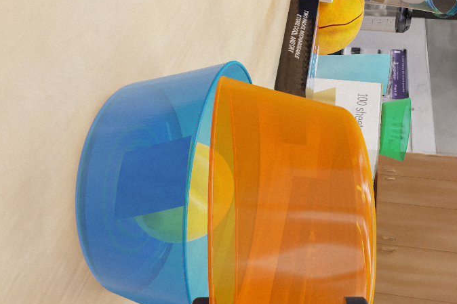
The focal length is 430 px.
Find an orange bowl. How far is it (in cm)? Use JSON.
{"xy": [282, 296], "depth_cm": 12.0}
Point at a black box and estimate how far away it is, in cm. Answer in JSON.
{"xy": [300, 12], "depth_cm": 60.2}
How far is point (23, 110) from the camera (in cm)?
13.1
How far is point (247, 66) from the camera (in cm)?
40.2
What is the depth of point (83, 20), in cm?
15.6
